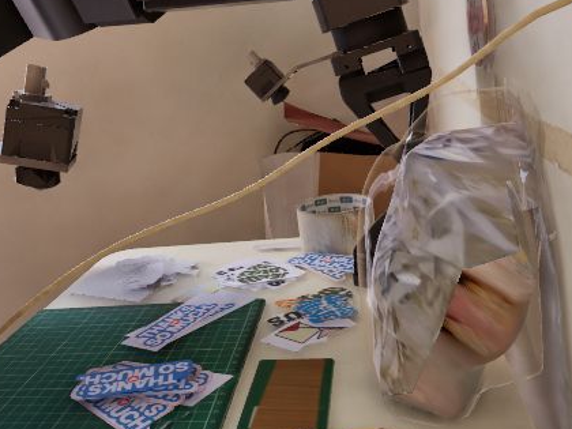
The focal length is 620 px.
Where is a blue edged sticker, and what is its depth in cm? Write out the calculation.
Location: (165, 373)
Edges: (86, 386), (189, 371)
Span in pixels = √((189 - 86)² + (386 - 371)²) = 104 px
True span ≈ 7.1 cm
Distance from the camera = focal length · true span / span in pixels = 620 · 7.1 / 104 = 42.3 cm
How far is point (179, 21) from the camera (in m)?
1.062
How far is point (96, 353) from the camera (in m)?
0.492
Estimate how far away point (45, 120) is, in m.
0.228
